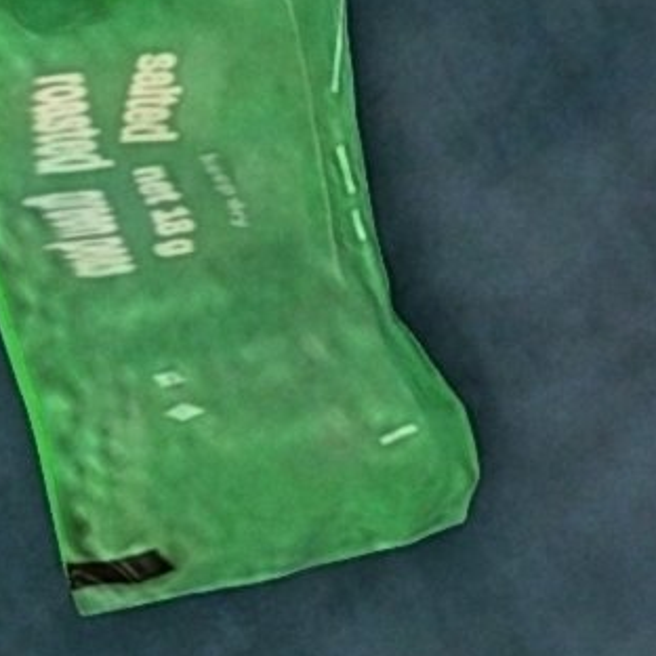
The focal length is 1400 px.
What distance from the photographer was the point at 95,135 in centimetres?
20.4

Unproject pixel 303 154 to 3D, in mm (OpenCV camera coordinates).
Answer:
(-4, -25, 205)

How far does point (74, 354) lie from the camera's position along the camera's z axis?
21.1 cm

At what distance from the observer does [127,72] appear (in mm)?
202

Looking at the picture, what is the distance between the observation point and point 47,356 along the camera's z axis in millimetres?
212

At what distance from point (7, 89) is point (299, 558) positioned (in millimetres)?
82

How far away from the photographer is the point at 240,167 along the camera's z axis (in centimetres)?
20.4

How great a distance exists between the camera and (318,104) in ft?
0.67

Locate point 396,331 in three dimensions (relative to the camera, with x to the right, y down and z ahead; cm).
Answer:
(1.0, 0.0, 20.9)

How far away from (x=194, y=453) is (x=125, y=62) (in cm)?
5.9

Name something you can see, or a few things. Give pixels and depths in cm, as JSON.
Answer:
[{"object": "green sachet", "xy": [156, 125], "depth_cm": 20.3}]

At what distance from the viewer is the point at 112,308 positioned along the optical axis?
208 mm

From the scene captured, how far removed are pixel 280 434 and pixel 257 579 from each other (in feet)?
0.08

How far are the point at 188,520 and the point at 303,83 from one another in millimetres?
68

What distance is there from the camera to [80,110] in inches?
8.00
